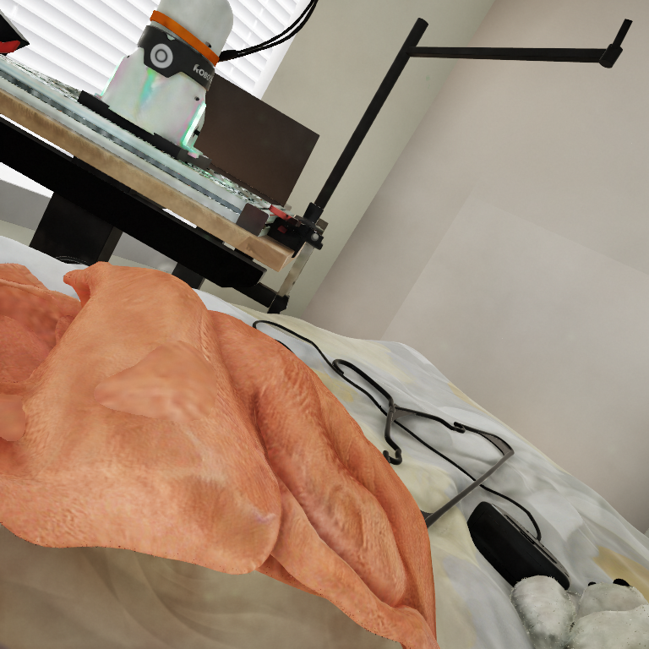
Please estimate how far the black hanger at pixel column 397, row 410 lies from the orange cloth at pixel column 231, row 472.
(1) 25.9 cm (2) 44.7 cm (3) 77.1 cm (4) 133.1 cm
(2) 44.7 cm

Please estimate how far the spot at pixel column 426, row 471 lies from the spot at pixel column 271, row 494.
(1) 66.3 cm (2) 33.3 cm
(2) 33.3 cm

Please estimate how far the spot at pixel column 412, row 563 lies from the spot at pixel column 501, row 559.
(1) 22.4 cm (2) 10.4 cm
(1) 22.4 cm

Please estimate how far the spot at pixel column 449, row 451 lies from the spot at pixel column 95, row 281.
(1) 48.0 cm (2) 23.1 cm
(1) 48.0 cm

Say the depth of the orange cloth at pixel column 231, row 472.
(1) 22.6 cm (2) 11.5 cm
(1) 22.6 cm

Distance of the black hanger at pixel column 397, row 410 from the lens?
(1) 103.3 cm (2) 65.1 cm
(2) 65.1 cm

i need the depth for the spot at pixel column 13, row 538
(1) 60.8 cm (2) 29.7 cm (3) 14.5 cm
(2) 29.7 cm

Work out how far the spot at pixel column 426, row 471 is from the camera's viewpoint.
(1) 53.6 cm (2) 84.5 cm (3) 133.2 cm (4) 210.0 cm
(1) 53.6 cm

